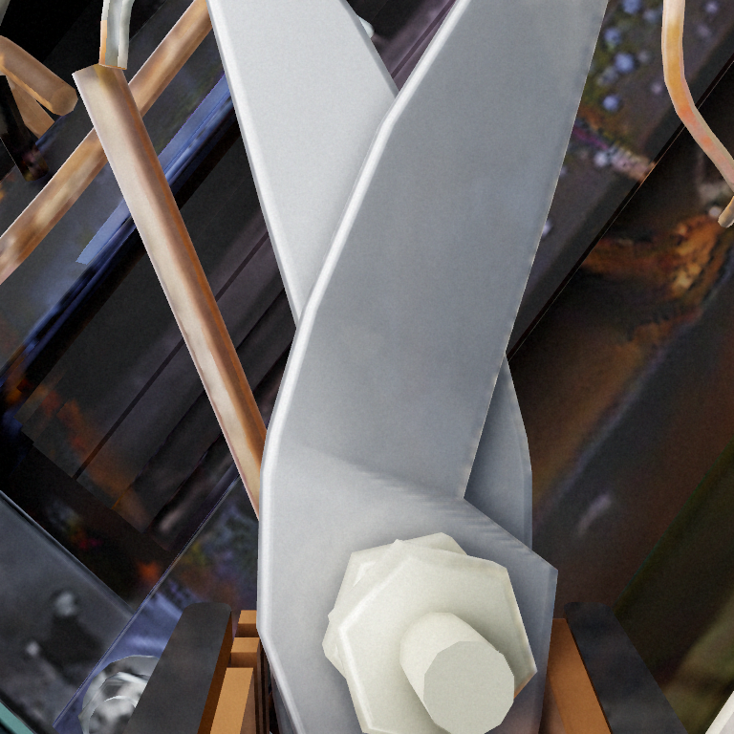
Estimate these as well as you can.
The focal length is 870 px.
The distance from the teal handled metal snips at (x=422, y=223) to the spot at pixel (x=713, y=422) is 22.9 cm.
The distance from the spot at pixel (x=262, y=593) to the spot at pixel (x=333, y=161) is 3.6 cm.
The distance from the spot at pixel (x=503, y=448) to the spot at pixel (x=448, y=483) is 0.8 cm.
